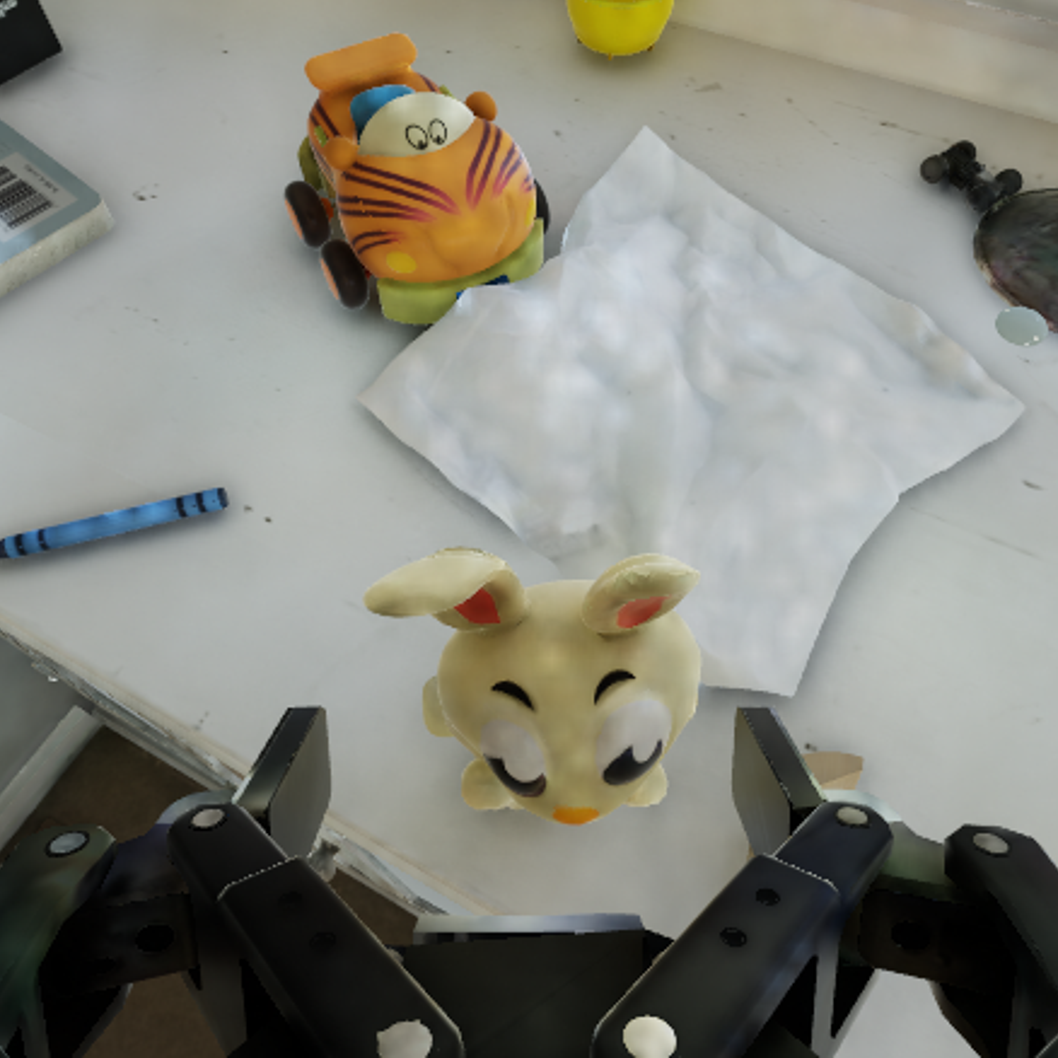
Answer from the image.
narrower than 200mm, the orange toy car located at [397, 141]? Answer: Yes
Roughly how far is the cream bunny toy located at [508, 687] from the orange toy car located at [397, 141] in the actual scene in mm? Answer: 226mm
For my depth test, please say which of the cream bunny toy located at [508, 687] and the orange toy car located at [397, 141] is the farther object. Answer: The orange toy car
